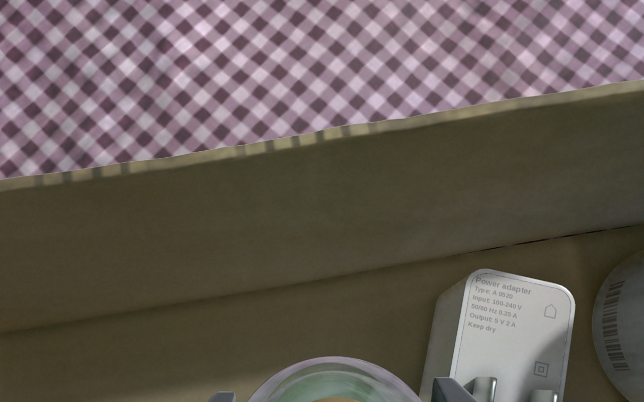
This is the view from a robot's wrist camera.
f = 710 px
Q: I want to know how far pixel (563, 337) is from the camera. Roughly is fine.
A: Approximately 16 cm
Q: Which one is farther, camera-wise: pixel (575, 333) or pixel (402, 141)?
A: Pixel (575, 333)
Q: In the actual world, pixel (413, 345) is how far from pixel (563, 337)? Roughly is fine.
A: Approximately 5 cm
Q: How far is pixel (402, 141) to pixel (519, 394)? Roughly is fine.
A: Approximately 8 cm
